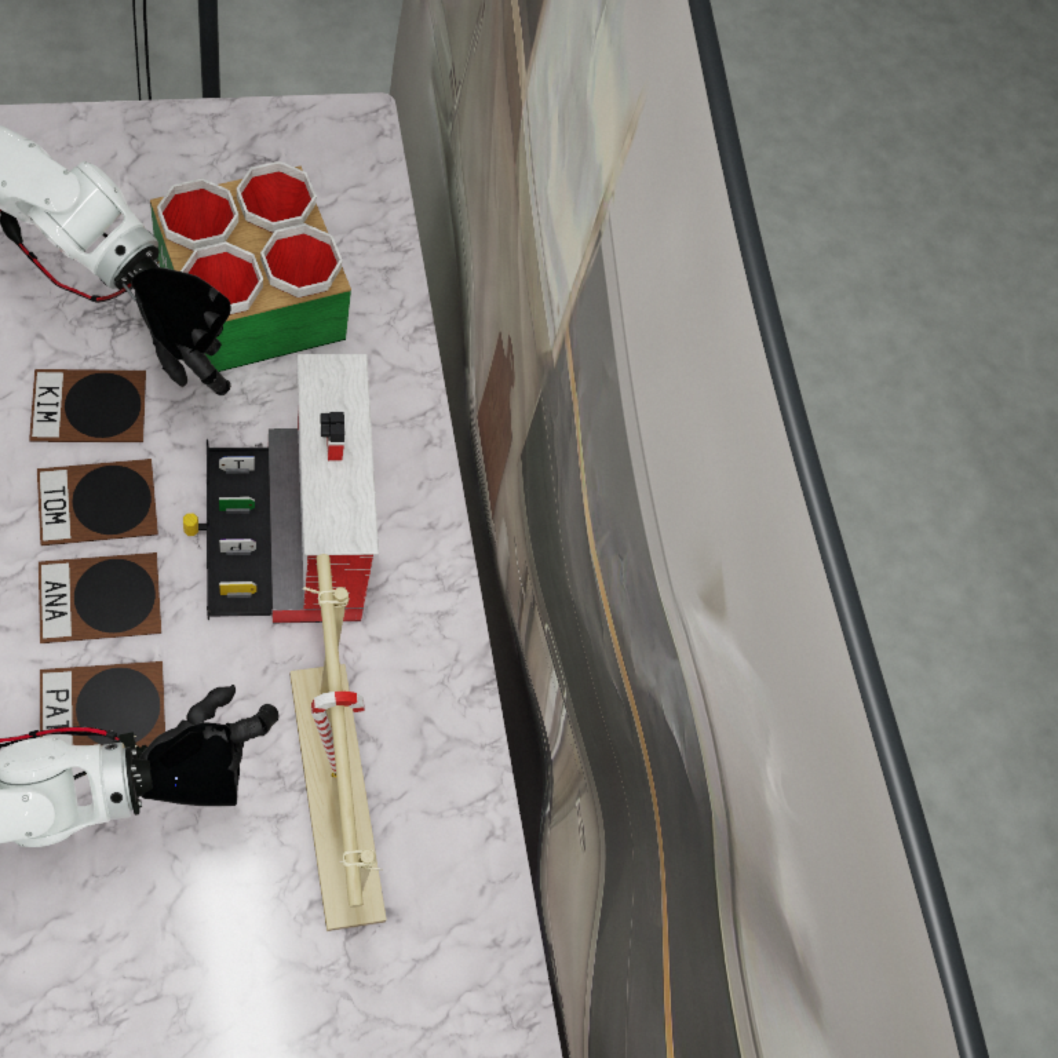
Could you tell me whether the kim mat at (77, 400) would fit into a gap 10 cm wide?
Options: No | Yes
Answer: No
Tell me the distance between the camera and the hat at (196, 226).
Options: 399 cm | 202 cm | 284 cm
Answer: 202 cm
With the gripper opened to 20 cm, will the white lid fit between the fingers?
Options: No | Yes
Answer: Yes
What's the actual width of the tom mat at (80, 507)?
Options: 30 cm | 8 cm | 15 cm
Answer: 15 cm
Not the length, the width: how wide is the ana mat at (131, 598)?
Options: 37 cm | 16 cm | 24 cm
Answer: 16 cm
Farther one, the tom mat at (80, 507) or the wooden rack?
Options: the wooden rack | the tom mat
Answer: the tom mat
